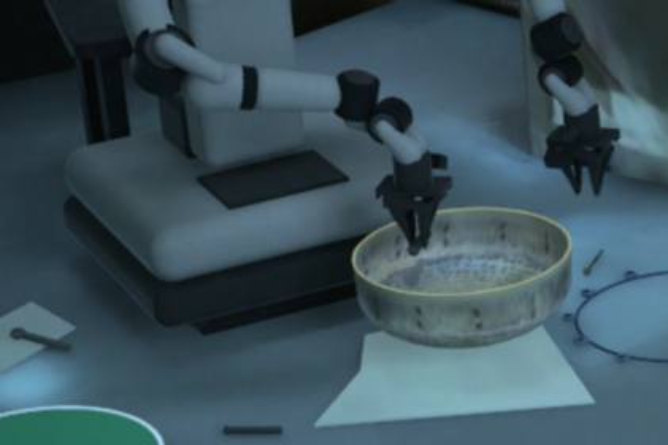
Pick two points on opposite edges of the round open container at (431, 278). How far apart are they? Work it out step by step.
Real span ≈ 31.7 cm
Edges: (355, 278), (570, 278)
Span in the image = 570 − 355 = 215 px
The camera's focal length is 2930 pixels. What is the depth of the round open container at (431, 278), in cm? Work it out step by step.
Distance from the camera = focal length × real span ÷ span in the image = 2930 × 31.7 ÷ 215 = 432.0 cm
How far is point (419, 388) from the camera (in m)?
4.28
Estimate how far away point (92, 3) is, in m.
4.89
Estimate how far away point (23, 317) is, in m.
4.63
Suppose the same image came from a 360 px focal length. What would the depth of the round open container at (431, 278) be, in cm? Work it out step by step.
Distance from the camera = focal length × real span ÷ span in the image = 360 × 31.7 ÷ 215 = 53.1 cm
